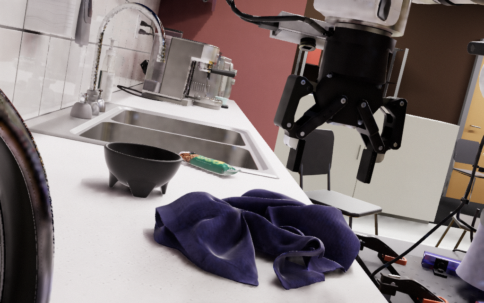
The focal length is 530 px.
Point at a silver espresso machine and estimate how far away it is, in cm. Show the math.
Location: (181, 54)
Edge pixels: (173, 103), (188, 39)
Size in pixels = √((188 - 173)² + (103 - 39)²) = 66 px
True size ≈ 30.1 cm
Depth = focal length · true size / size in pixels = 530 · 30.1 / 66 = 241.7 cm
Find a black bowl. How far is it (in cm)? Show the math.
Location: (148, 167)
Edge pixels: (106, 165), (173, 176)
Size in pixels = √((173 - 106)² + (176 - 165)²) = 68 px
True size ≈ 10.1 cm
Depth = focal length · true size / size in pixels = 530 · 10.1 / 68 = 78.7 cm
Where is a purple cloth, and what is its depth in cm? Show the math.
Location: (315, 237)
Edge pixels: (154, 214), (355, 259)
Size in pixels = √((355 - 154)² + (259 - 214)²) = 206 px
True size ≈ 25.2 cm
Depth = focal length · true size / size in pixels = 530 · 25.2 / 206 = 64.8 cm
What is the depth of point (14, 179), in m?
0.204
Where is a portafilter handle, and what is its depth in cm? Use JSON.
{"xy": [227, 73], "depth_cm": 252.8}
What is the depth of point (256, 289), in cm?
54.8
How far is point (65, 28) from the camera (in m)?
1.103
